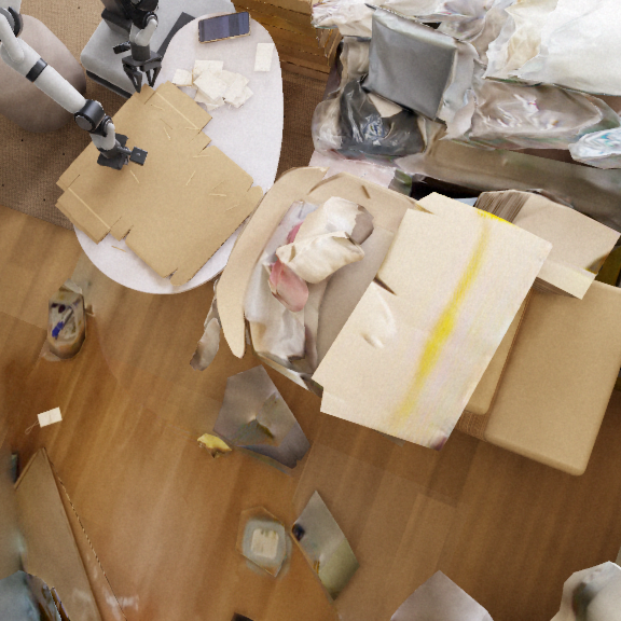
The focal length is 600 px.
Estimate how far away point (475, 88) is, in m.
1.56
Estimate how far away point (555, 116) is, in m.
1.48
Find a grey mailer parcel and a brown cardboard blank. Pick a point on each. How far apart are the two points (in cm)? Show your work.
Grey mailer parcel: at (443, 70), depth ~ 162.2 cm
Brown cardboard blank: at (161, 214), depth ~ 178.4 cm
Gap in the image plane ~ 87.6 cm
Depth gap = 178.4 - 162.2 = 16.2 cm
Total distance = sqrt(gap in the image plane**2 + depth gap**2) = sqrt(87.6**2 + 16.2**2) = 89.1 cm
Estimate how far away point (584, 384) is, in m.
1.34
